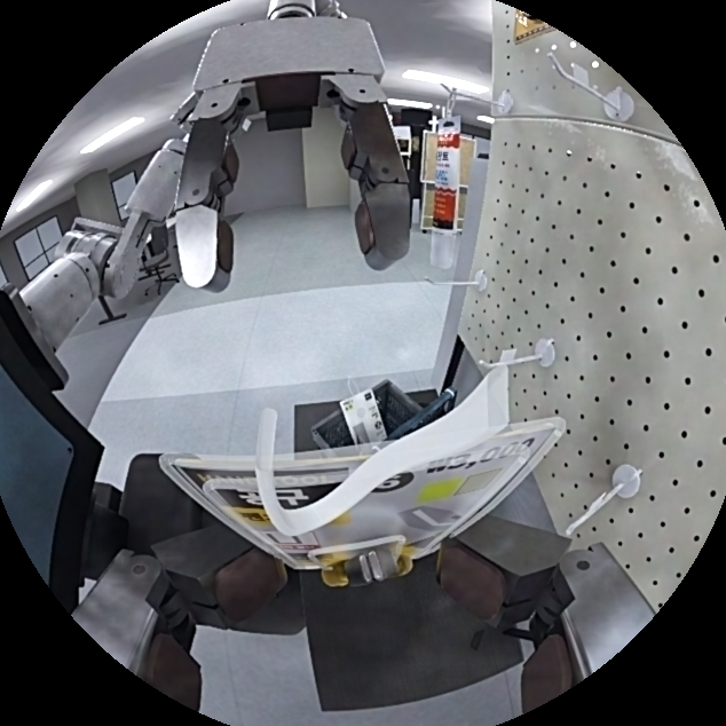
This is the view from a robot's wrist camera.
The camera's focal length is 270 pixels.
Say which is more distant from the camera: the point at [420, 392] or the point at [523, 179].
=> the point at [420, 392]
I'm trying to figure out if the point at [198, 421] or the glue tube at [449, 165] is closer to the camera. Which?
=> the glue tube at [449, 165]
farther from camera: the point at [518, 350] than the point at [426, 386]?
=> no
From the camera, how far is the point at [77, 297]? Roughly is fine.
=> 22 centimeters
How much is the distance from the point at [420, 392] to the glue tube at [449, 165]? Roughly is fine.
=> 59 centimeters
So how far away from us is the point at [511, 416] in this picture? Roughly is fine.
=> 35 centimeters
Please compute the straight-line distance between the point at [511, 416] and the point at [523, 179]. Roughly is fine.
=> 33 centimeters
